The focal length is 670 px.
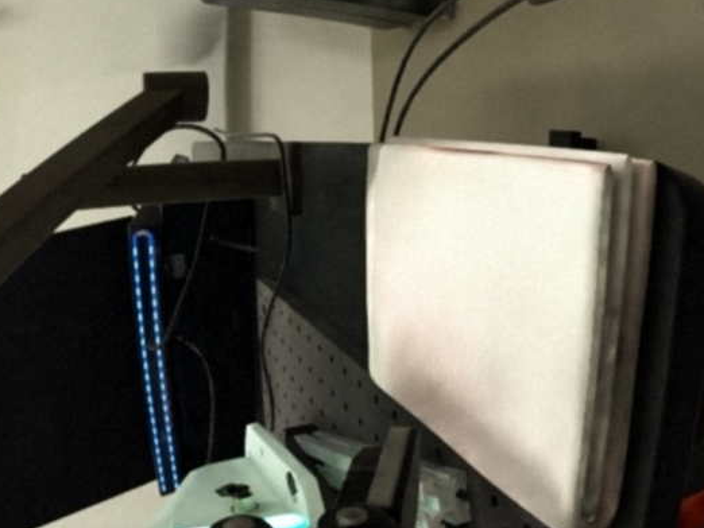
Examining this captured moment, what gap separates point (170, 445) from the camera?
0.75 metres

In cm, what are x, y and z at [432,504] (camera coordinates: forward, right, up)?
(29.6, 3.5, -11.1)

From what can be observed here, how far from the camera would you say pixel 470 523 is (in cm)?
29.6

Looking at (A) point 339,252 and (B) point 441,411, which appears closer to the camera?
(B) point 441,411

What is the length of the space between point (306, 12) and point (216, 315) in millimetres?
1343

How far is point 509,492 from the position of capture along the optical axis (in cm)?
23.4

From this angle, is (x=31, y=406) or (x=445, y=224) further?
(x=31, y=406)

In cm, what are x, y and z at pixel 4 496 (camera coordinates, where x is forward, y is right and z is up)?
(67.5, -40.7, -25.5)

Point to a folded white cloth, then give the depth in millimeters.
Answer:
(559, 278), 197 millimeters

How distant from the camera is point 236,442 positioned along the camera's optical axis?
2.627 feet

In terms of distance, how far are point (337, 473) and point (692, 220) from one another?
29.9 cm

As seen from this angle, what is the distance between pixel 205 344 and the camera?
73.4 cm

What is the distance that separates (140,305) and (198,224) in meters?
0.10

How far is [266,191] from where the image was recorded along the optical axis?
0.54 m

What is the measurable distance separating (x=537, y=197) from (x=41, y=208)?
205mm

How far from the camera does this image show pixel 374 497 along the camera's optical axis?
11.7 cm

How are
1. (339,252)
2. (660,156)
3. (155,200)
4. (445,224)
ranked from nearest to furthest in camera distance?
(445,224) < (339,252) < (155,200) < (660,156)

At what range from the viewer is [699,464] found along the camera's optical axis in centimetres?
43.3
